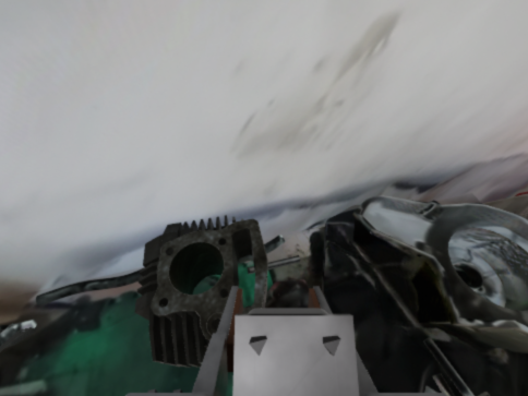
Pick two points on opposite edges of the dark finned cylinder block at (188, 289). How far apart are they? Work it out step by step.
Actual span ≈ 12.9 cm
Edge pixels: (138, 288), (267, 293)
Span in pixels = √((267 - 138)² + (293 - 288)²) = 129 px
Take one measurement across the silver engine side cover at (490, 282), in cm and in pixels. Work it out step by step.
Actual span ≈ 13.7 cm
Edge pixels: (473, 337), (512, 212)
Span in pixels = √((512 - 473)² + (337 - 212)²) = 131 px
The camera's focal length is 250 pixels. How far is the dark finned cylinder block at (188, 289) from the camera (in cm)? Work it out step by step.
Distance from the camera = focal length · actual span / span in pixels = 250 · 12.9 / 129 = 25.0 cm
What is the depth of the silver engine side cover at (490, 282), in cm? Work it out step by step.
Distance from the camera = focal length · actual span / span in pixels = 250 · 13.7 / 131 = 26.1 cm
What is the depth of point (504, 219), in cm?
27.0
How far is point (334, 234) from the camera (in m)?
0.339
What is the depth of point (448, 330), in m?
0.263
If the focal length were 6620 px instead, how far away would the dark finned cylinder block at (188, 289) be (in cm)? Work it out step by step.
Distance from the camera = focal length · actual span / span in pixels = 6620 · 12.9 / 129 = 662.0 cm
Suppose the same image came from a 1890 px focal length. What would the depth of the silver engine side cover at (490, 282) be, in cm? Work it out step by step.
Distance from the camera = focal length · actual span / span in pixels = 1890 · 13.7 / 131 = 197.7 cm
